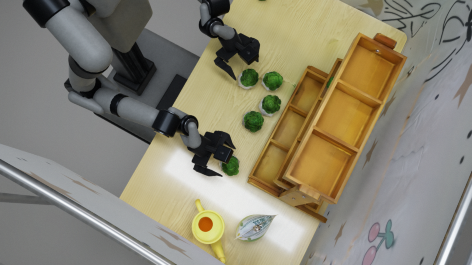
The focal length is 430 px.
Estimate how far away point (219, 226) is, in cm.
123.4
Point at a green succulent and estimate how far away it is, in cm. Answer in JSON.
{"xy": [268, 80], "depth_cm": 138.9}
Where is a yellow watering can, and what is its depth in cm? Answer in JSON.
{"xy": [209, 221], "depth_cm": 134.1}
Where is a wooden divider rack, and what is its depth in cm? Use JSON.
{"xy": [299, 169], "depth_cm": 102.8}
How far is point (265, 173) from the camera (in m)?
1.373
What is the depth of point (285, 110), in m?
1.370
